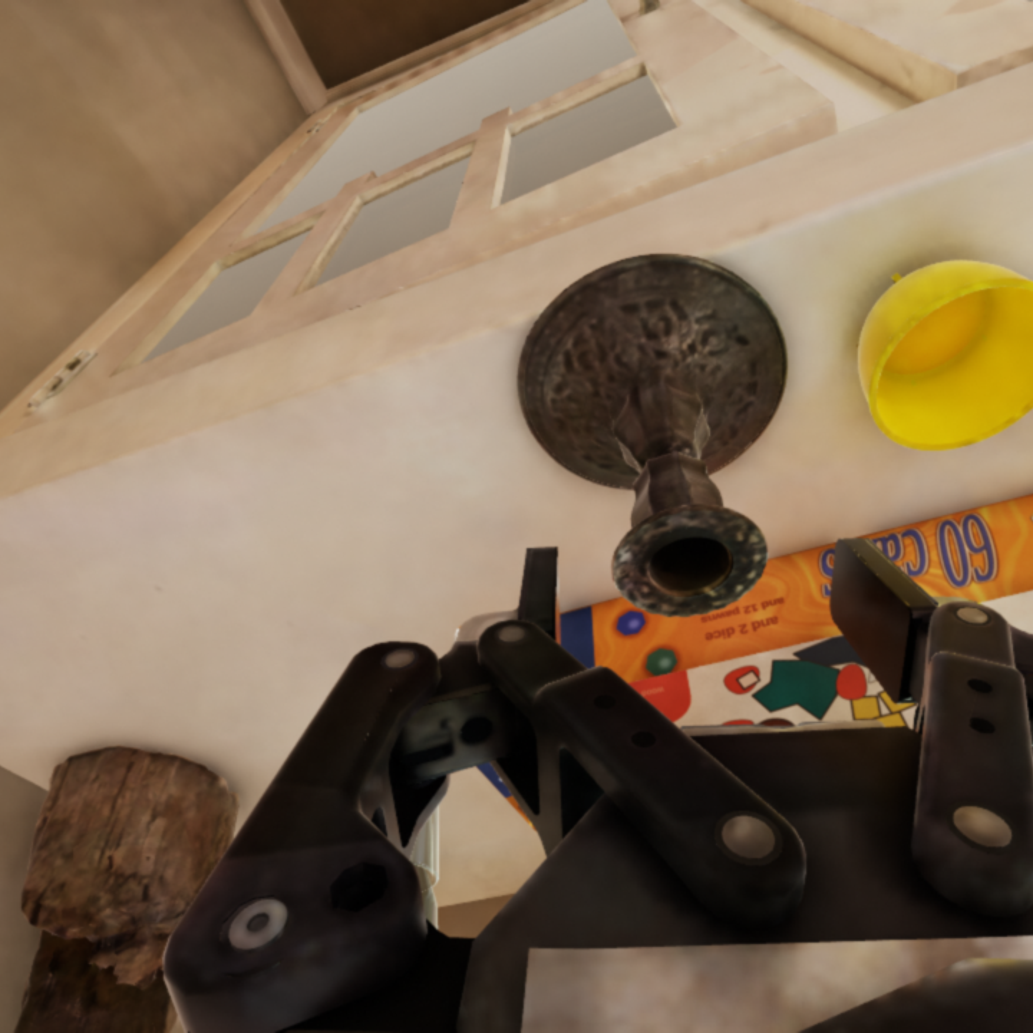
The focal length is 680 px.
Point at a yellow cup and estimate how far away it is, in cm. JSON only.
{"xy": [914, 365], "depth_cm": 24.1}
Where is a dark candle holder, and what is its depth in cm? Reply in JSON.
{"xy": [607, 396], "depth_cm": 22.5}
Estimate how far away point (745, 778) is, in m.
0.088
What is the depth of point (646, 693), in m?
0.272
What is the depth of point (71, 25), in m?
0.616
